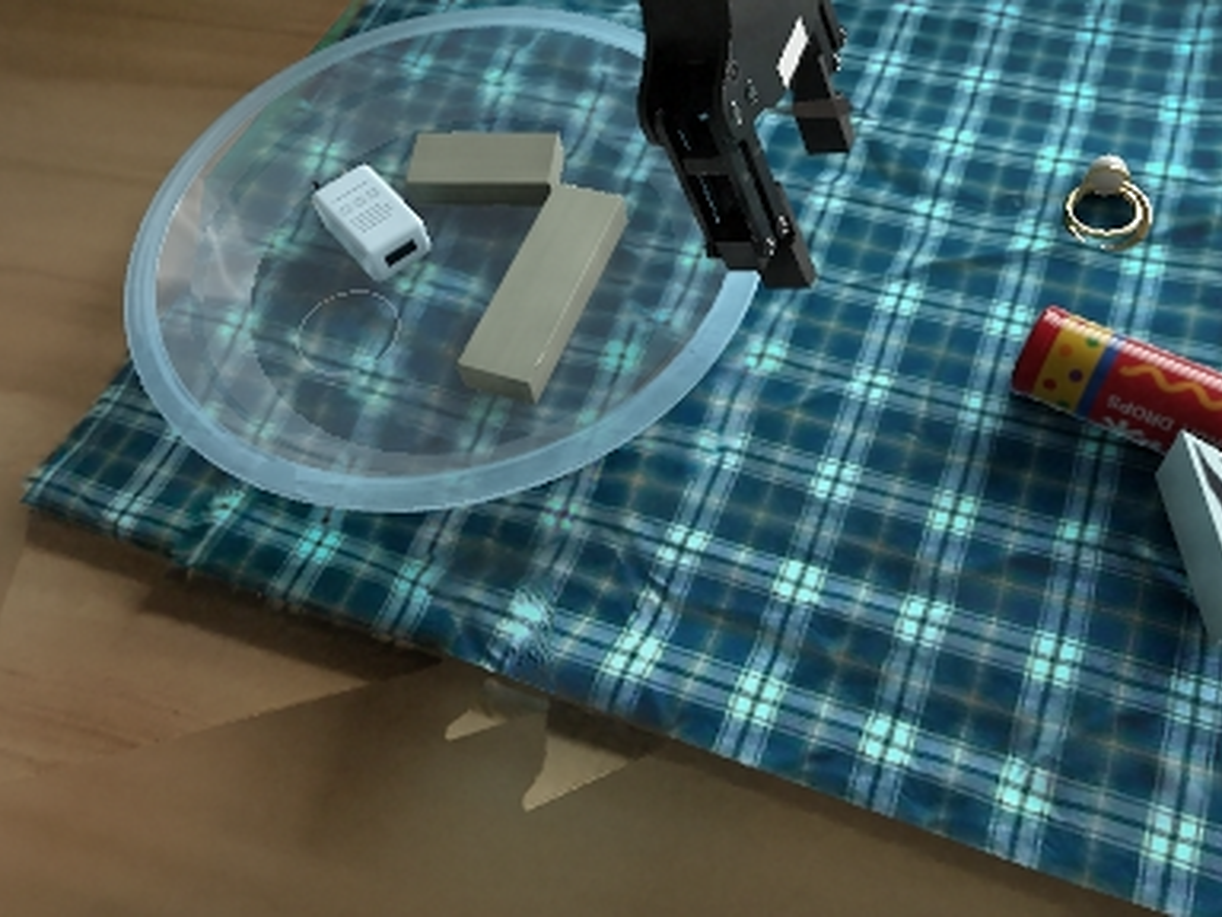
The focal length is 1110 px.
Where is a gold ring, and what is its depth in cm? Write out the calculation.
Pixel: (1112, 179)
Edge pixels: (1079, 184), (1145, 234)
Size in pixels = √((1145 - 1079)² + (234 - 184)²) = 83 px
Actual size ≈ 2.9 cm
Distance from the camera = focal length · actual size / size in pixels = 1110 · 2.9 / 83 = 38.8 cm
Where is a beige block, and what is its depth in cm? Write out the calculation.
Pixel: (558, 249)
Edge pixels: (506, 272), (581, 310)
Size in pixels = √((581 - 506)² + (310 - 272)²) = 84 px
Actual size ≈ 3.0 cm
Distance from the camera = focal length · actual size / size in pixels = 1110 · 3.0 / 84 = 39.6 cm
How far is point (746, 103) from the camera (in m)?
0.281
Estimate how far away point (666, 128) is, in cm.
28.5
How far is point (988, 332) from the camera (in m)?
0.383
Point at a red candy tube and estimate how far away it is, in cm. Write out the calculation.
Pixel: (1175, 396)
Edge pixels: (1155, 448), (1190, 359)
Size in pixels = √((1190 - 1155)² + (448 - 359)²) = 96 px
Actual size ≈ 2.8 cm
Distance from the camera = focal length · actual size / size in pixels = 1110 · 2.8 / 96 = 32.4 cm
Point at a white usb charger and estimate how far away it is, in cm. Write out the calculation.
Pixel: (377, 221)
Edge pixels: (336, 181), (410, 264)
Size in pixels = √((410 - 336)² + (264 - 181)²) = 111 px
Actual size ≈ 4.4 cm
Distance from the camera = focal length · actual size / size in pixels = 1110 · 4.4 / 111 = 44.0 cm
